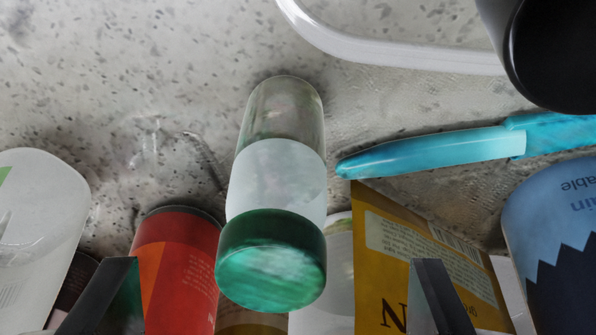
Compared with pixel (248,42), pixel (72,147) is farther from the lens by 46 millimetres.
Compared with pixel (543,38), pixel (385,189) is farther from the lens by 244 millimetres.
The actual distance between the blue rod @ (382,164) and pixel (543,38) is close to 215 millimetres.
The blue rod @ (382,164) has a depth from the camera of 310 millimetres.
